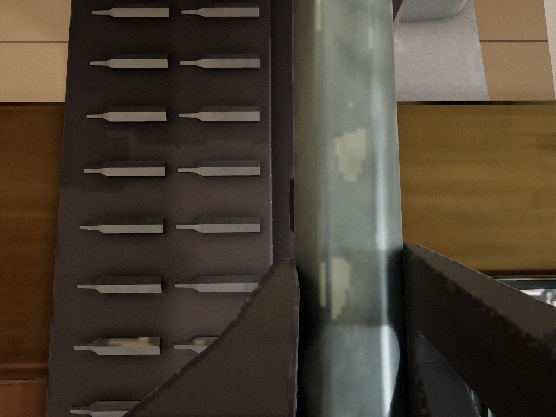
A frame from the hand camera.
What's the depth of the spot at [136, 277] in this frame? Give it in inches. ~4.7 inches.
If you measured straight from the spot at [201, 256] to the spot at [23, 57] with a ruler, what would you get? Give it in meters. ~0.980 meters.
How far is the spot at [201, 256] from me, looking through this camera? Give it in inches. ~4.8 inches.
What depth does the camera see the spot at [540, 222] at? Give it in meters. ~0.145 meters.
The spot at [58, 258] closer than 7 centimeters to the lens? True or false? False.
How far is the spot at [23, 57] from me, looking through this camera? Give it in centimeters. ~94.1 centimeters.
